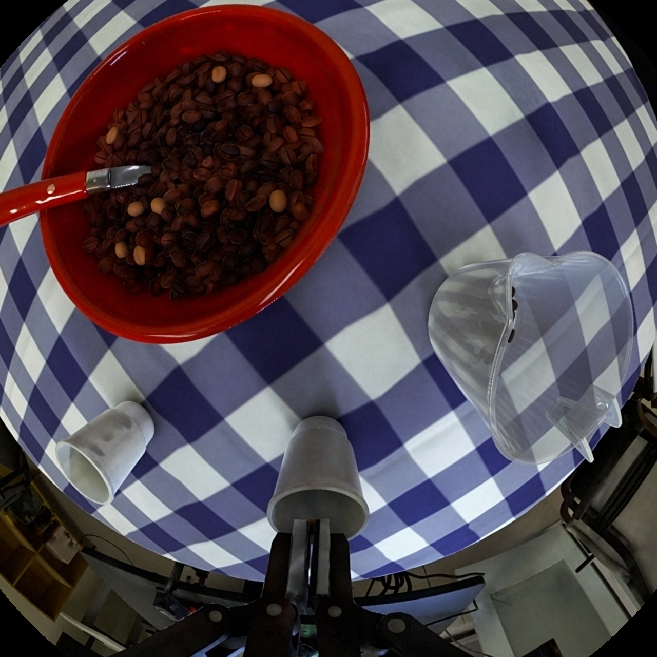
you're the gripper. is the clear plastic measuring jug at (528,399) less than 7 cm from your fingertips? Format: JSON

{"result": false}

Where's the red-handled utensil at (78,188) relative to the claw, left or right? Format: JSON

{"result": "left"}

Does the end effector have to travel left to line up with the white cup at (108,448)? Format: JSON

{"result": true}

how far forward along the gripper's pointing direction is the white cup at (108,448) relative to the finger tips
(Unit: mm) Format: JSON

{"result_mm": 19}

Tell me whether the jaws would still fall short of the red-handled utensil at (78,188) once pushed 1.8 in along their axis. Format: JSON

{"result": false}

